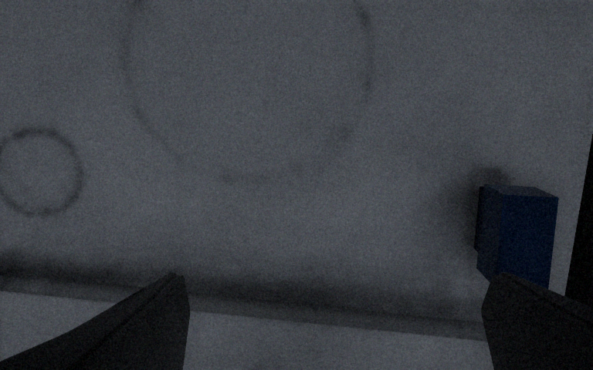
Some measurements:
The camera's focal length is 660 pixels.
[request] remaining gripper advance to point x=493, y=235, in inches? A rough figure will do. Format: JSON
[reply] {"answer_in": 1}
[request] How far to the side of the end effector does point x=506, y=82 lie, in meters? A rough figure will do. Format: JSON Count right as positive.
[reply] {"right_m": 0.05}
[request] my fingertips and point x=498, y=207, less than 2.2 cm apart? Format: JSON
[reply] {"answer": false}
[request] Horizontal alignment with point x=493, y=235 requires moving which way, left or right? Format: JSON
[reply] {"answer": "right"}
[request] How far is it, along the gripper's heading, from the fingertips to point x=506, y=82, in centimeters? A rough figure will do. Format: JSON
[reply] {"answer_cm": 7}
